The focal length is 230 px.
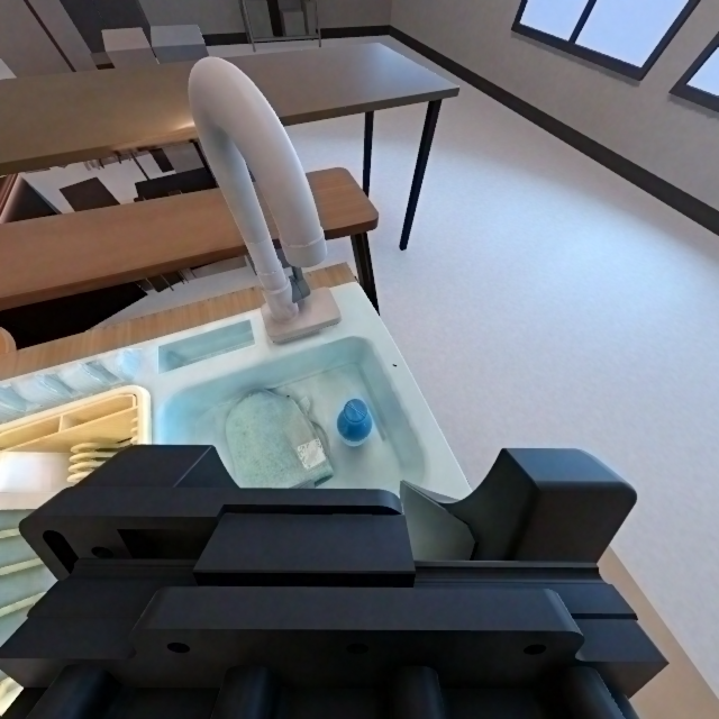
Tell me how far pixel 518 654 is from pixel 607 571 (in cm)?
39.0

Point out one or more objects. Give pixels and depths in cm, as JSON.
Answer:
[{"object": "faucet spout", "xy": [214, 83], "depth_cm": 7.9}, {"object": "green cloth", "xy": [256, 419], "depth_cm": 24.6}]

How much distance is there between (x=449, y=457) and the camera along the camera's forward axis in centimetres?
19.7

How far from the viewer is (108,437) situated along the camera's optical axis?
215 millimetres

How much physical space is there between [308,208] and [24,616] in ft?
1.19

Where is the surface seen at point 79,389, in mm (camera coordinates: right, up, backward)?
(-249, -26, -205)

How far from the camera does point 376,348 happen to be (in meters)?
0.24

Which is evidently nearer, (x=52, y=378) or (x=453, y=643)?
(x=453, y=643)

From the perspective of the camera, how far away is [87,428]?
197 mm

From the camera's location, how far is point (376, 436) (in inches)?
10.19

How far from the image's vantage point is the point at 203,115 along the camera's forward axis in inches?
3.75

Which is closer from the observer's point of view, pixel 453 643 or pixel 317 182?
pixel 453 643

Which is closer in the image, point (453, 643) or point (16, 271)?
point (453, 643)

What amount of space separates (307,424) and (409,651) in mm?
240

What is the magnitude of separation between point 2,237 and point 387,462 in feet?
1.75

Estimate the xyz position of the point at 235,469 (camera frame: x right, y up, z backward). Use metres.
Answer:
(-0.126, -0.111, -0.234)

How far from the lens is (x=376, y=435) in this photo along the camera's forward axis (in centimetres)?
25.9

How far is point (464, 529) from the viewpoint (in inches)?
2.59
